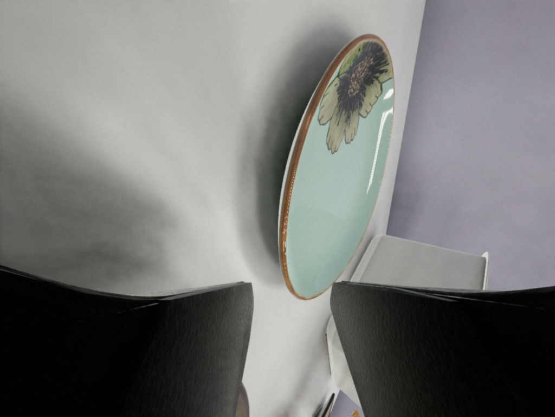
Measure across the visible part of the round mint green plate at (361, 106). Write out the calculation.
Real span ≈ 17.7 cm
Edges: (302, 300), (369, 33)
Span in the image = √((369 - 302)² + (300 - 33)²) = 275 px
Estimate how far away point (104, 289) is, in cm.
7.7
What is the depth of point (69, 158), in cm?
6.0
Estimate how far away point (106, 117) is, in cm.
6.4
